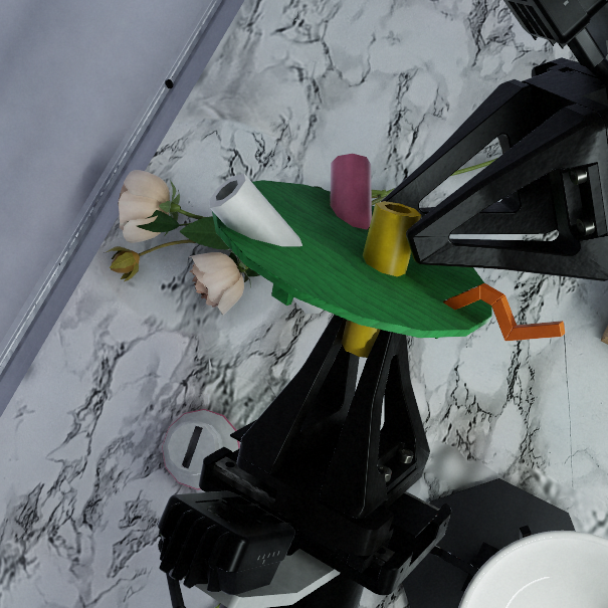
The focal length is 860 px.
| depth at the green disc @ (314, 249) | 34.1 centimetres |
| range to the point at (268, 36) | 83.2 centimetres |
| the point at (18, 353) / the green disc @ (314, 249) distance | 54.5 centimetres |
